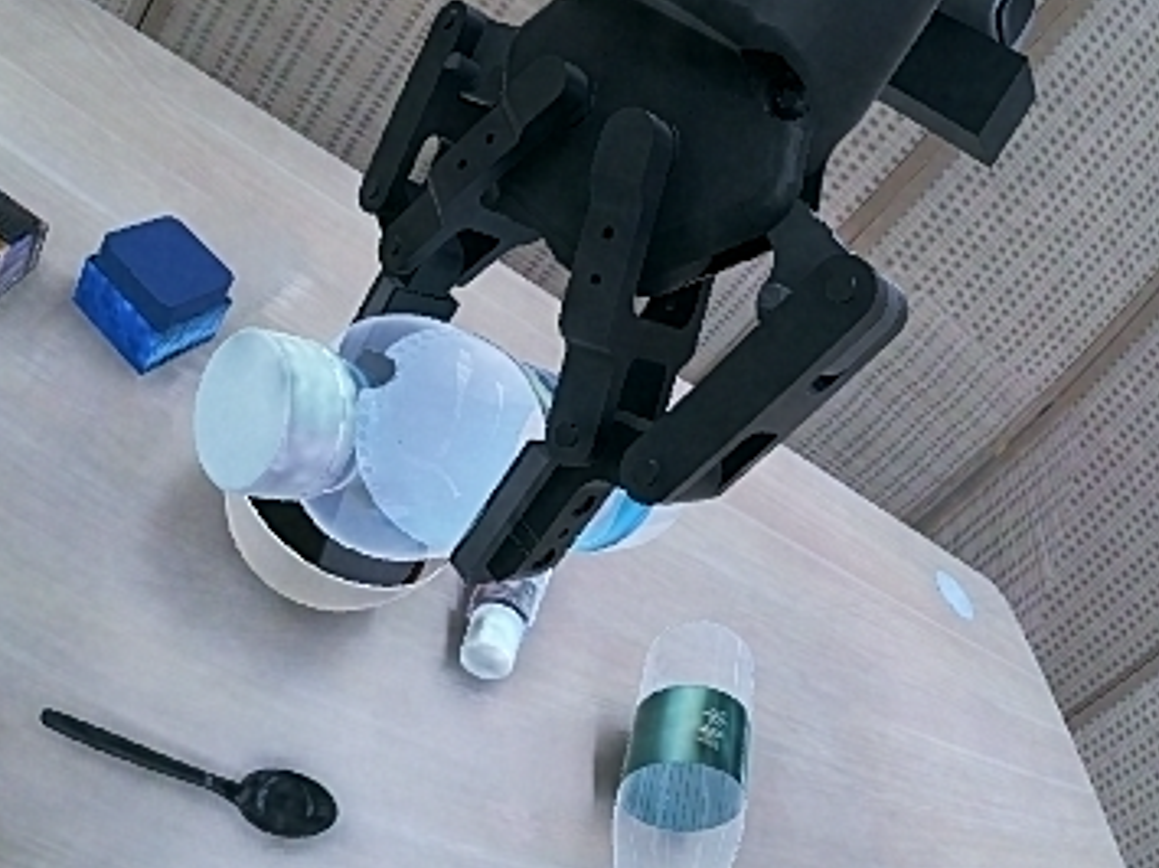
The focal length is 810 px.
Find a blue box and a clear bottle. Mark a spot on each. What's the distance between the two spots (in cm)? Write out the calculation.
Blue box: at (168, 295), depth: about 36.9 cm
Clear bottle: at (439, 409), depth: about 15.7 cm
Gap across the image: about 18.8 cm
Depth gap = 36.9 - 15.7 = 21.2 cm
Straight-line distance = sqrt(gap across the image^2 + depth gap^2) = sqrt(18.8^2 + 21.2^2) = 28.3 cm
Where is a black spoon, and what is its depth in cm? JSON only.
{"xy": [311, 810], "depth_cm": 26.7}
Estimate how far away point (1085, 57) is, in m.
0.960
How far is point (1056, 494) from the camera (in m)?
1.237
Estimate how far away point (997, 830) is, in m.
0.565
